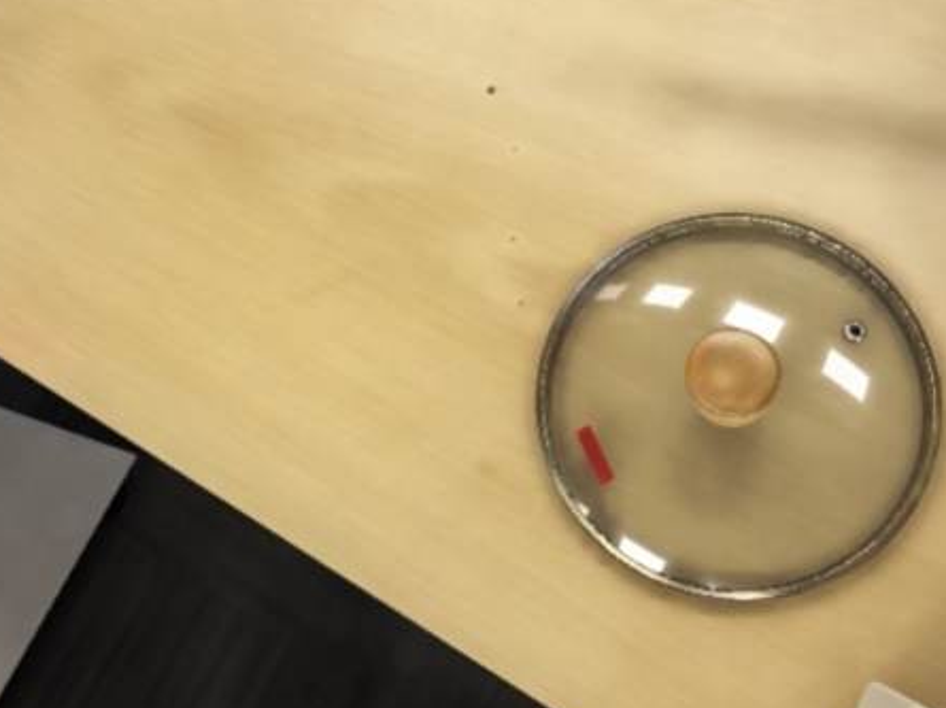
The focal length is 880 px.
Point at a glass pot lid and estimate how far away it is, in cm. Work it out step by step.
Position in the image: (776, 473)
Endpoints: (535, 407), (941, 407)
Size in the image = 941 − 535 = 406 px
Real size ≈ 16.5 cm
Distance = focal length × real size ÷ size in the image = 880 × 16.5 ÷ 406 = 35.8 cm
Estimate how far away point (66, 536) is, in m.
1.188
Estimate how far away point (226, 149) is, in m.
0.477
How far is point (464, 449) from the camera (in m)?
0.401
